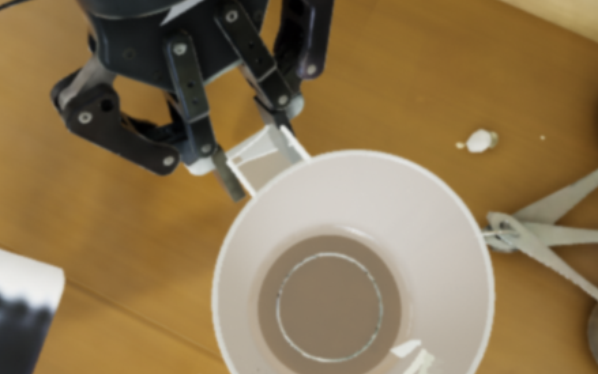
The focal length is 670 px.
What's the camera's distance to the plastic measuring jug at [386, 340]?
0.422 meters
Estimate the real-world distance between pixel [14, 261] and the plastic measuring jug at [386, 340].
0.279 meters
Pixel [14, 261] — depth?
0.190 meters
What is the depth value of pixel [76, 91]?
0.270 meters
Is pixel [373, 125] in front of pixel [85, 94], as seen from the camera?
nope
